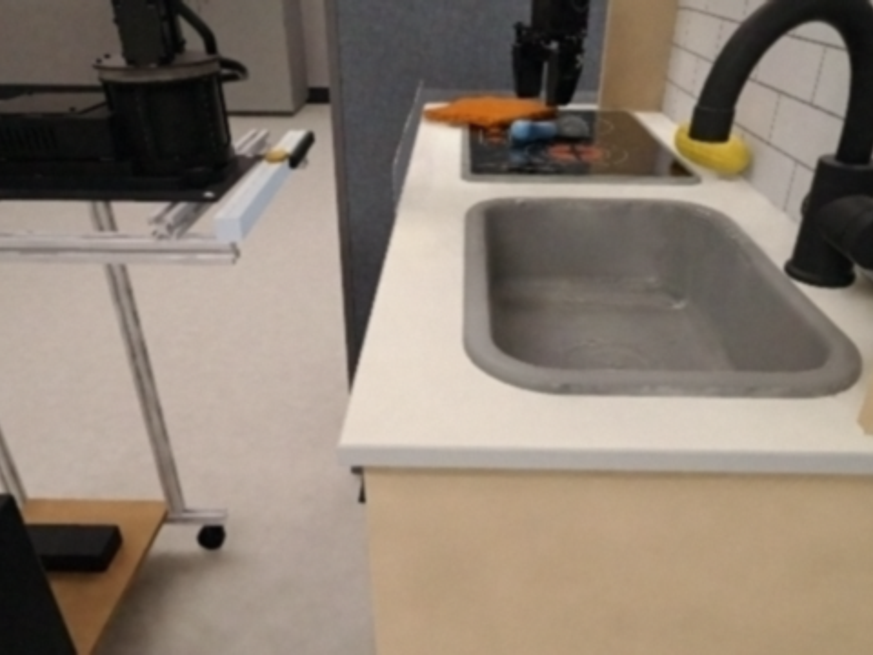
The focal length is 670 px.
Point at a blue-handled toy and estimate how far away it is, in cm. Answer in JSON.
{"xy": [571, 124], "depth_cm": 64.1}
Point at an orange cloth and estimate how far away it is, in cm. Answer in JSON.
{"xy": [486, 108], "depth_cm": 71.6}
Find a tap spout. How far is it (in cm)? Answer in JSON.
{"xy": [866, 117], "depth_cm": 33.2}
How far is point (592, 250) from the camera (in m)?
0.494
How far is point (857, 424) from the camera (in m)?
0.260
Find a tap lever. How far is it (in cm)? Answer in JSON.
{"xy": [872, 237], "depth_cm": 32.1}
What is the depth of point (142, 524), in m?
0.997
